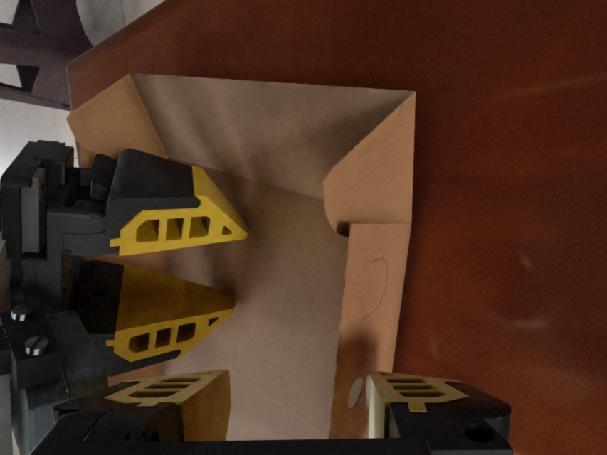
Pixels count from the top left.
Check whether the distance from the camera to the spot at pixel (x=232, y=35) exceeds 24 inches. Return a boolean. false
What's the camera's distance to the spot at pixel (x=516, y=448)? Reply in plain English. From the lens, the spot at pixel (x=516, y=448) is about 6.6 inches away.
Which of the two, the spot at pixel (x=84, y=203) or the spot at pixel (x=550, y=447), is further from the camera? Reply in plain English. Given the spot at pixel (x=84, y=203) and the spot at pixel (x=550, y=447), the farther one from the lens is the spot at pixel (x=84, y=203).
